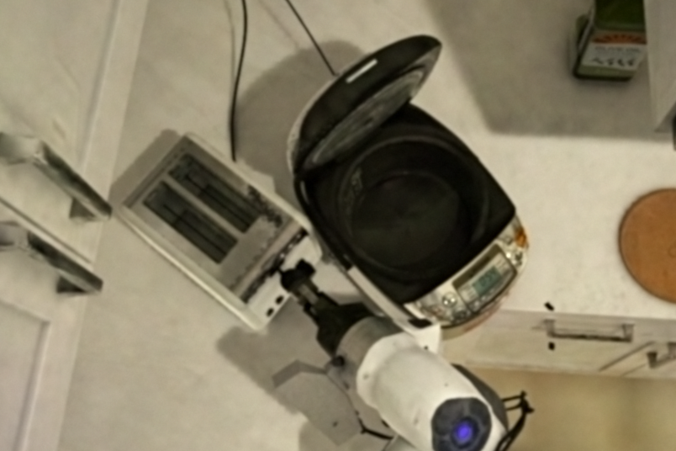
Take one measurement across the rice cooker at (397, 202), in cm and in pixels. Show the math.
Physical size ≈ 25.2 cm
Edge pixels: (320, 238), (482, 163)
Size in the image = √((482 − 320)² + (238 − 163)²) = 179 px
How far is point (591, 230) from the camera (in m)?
1.241
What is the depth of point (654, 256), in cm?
121.3
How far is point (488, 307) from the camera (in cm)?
105.6
